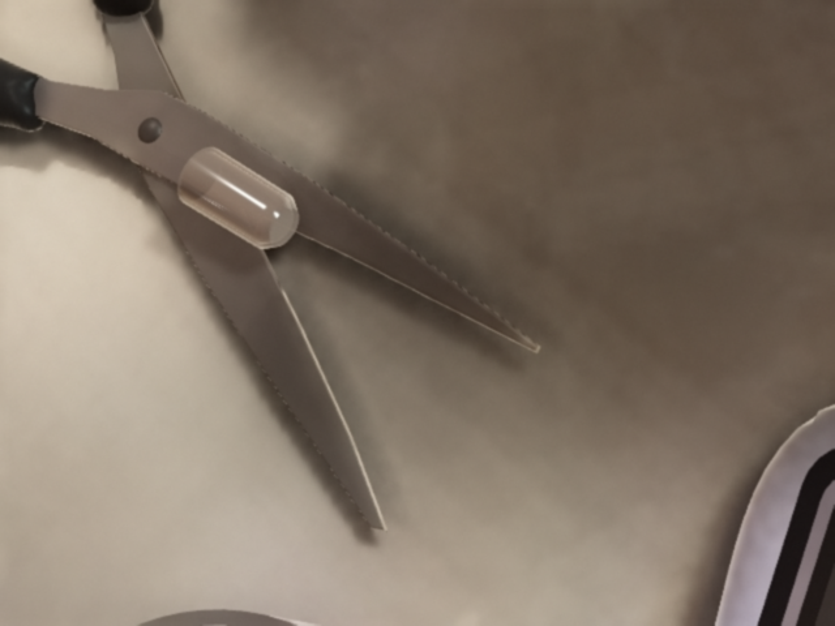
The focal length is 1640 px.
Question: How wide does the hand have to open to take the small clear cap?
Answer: 1.1 cm.

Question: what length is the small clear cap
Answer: 2.3 cm.

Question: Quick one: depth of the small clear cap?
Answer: 28.8 cm.

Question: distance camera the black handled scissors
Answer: 31.2 cm.

